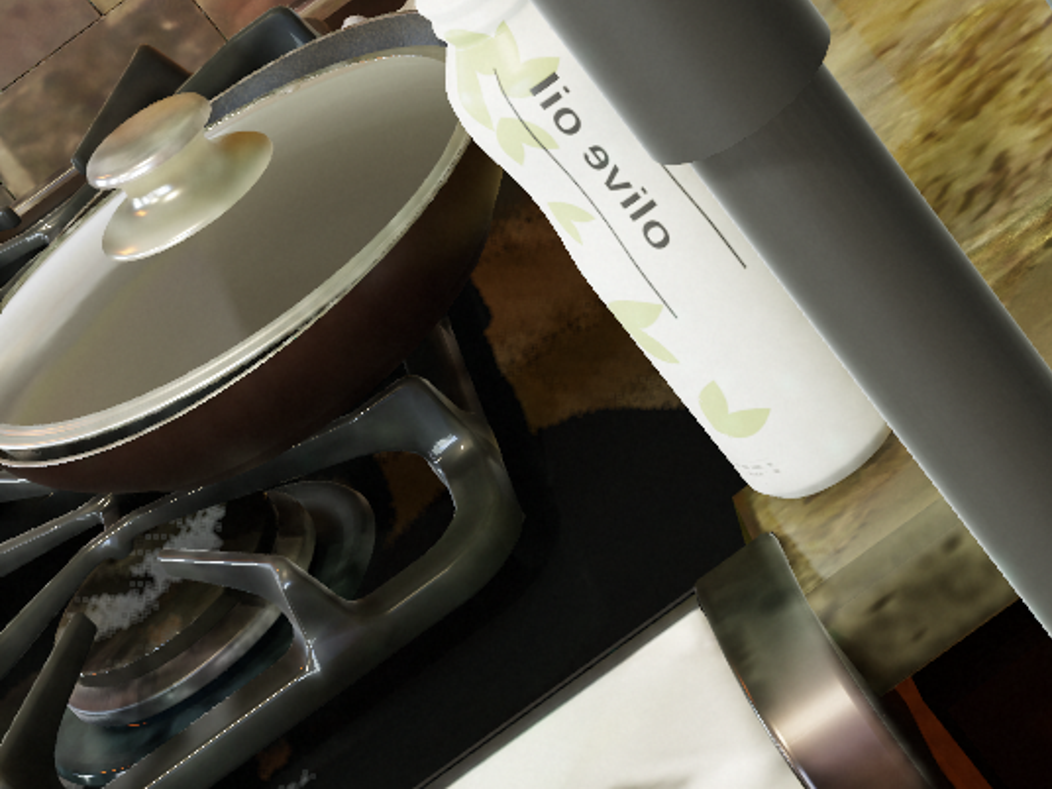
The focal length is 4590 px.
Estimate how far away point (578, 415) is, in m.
1.398
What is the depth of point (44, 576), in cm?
153.5
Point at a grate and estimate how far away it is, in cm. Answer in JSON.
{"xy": [428, 395], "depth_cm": 135.7}
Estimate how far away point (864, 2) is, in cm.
150.8
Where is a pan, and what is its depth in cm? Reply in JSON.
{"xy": [375, 305], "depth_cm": 132.9}
